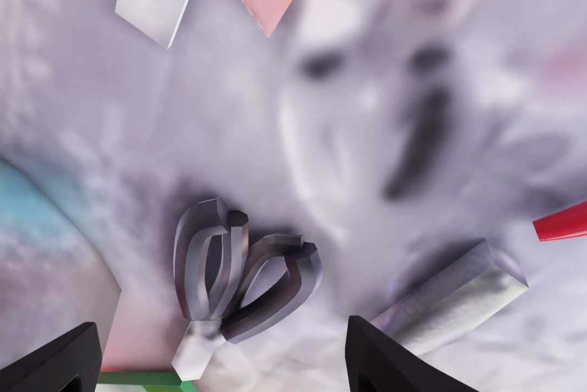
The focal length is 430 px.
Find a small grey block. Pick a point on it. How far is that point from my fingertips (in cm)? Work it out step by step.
Where the fingertips would meet: at (221, 337), depth ≈ 12.2 cm
Small grey block: at (439, 300), depth ≈ 15.9 cm
Ahead = object depth - fingertip depth = 15.9 - 12.2 = 3.7 cm
Right of the fingertips ≈ 7.8 cm
Down from the fingertips ≈ -0.3 cm
Total distance = √(ahead² + right² + down²) = √(3.7² + 7.8² + (-0.3)²) = 8.6 cm
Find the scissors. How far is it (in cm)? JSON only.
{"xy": [208, 328], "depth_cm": 20.0}
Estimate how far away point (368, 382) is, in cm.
10.8
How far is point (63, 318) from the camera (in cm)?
16.6
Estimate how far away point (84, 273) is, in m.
0.185
